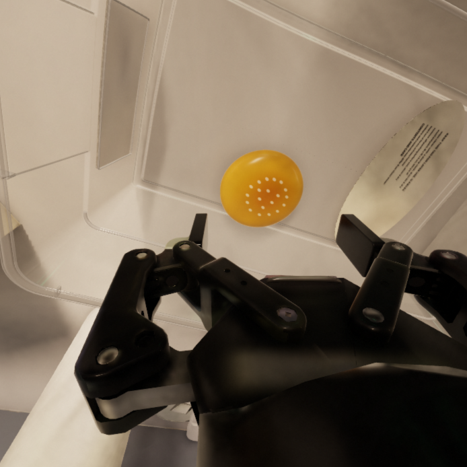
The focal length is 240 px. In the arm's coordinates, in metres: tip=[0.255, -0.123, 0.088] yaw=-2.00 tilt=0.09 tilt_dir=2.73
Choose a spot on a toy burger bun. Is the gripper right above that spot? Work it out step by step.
Toy burger bun: pixel (261, 194)
Going straight down, the gripper lands at: (261, 197)
Gap right in the image ≈ -0.001 m
Gap up in the image ≈ 0.004 m
Image right, in the arm's axes = (cos(yaw), sin(yaw)) = (cos(-2.00), sin(-2.00)) = (-0.416, -0.909)
Image up, in the arm's axes = (-sin(yaw), cos(yaw)) = (0.909, -0.416)
Move = gap right · image right + gap up · image up = -0.001 · (-0.416, -0.909) + 0.004 · (0.909, -0.416) = (0.004, -0.001) m
Goal = tip + move = (0.255, -0.123) + (0.004, -0.001) = (0.259, -0.124) m
Length of the move = √(0.004² + (-0.001)²) = 0.004 m
Lined up (within 0.02 m)? 0.004 < 0.02, so yes
